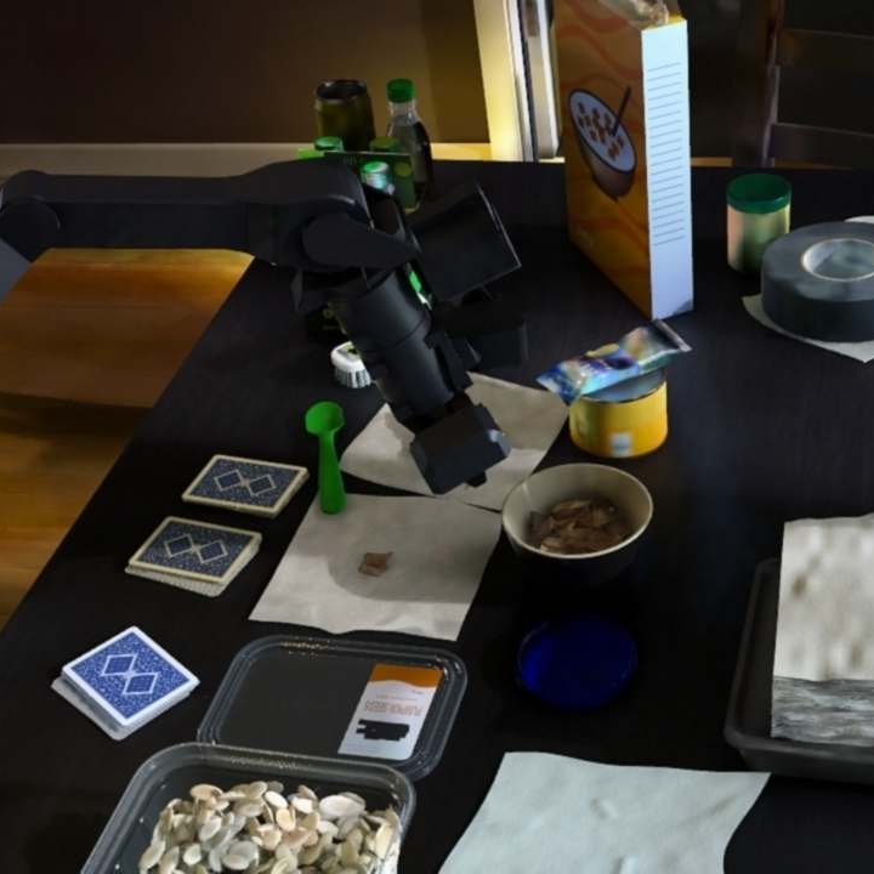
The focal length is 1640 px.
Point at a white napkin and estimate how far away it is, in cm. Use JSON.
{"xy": [315, 560], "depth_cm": 129.6}
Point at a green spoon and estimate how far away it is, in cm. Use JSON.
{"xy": [333, 489], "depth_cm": 136.0}
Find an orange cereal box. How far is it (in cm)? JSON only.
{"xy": [643, 94], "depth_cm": 142.8}
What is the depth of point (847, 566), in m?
1.124
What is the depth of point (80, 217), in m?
1.031
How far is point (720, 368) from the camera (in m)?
1.490
